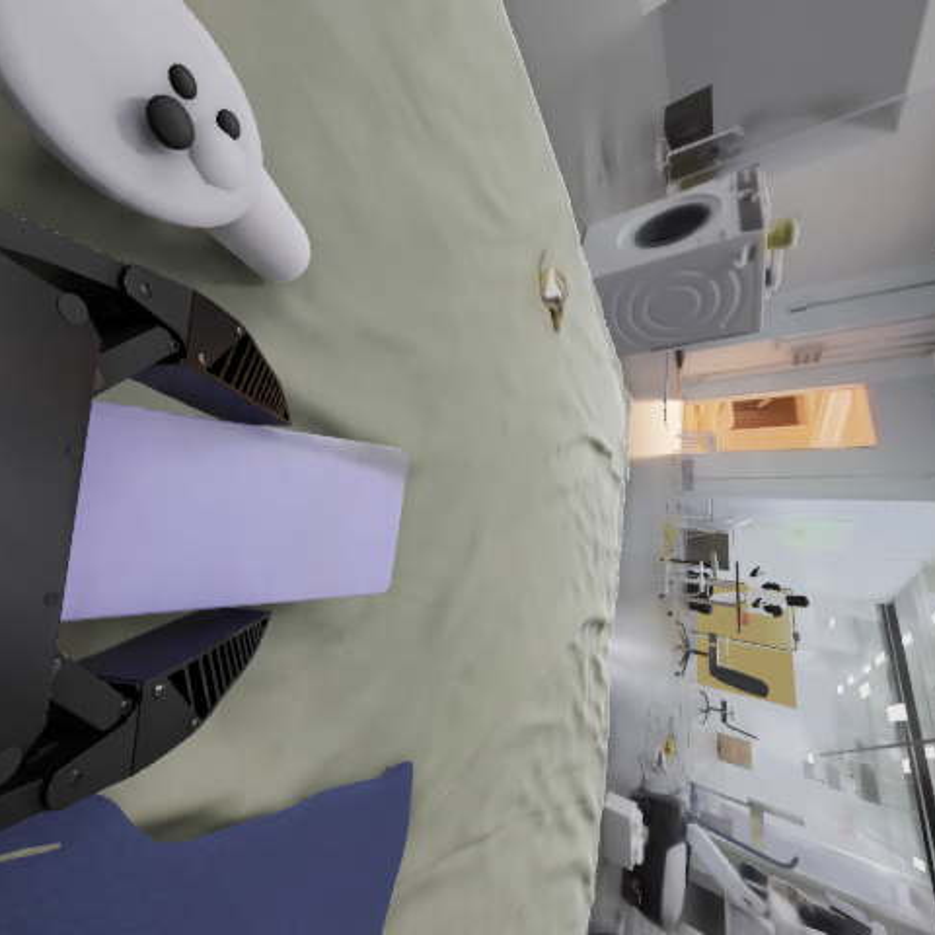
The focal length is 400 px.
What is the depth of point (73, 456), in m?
0.068
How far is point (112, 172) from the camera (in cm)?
12.2
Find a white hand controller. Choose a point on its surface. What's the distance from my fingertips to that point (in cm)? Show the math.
Where the fingertips would meet: at (266, 515), depth ≈ 17.9 cm
White hand controller: at (137, 131), depth ≈ 12.3 cm
Ahead = object depth − fingertip depth = 12.3 − 17.9 = -5.6 cm
Right of the fingertips ≈ -1.7 cm
Down from the fingertips ≈ -12.3 cm
Total distance = √(ahead² + right² + down²) = √((-5.6)² + (-1.7)² + (-12.3)²) = 13.6 cm
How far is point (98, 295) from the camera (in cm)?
9.3
